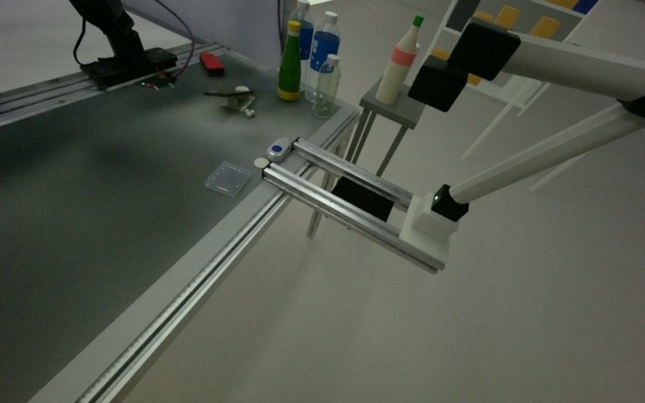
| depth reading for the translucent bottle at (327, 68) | 52.9 cm |
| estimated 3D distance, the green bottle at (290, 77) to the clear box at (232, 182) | 33.7 cm |
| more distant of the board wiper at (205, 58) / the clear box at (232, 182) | the board wiper |
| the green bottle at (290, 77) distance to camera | 57.9 cm |
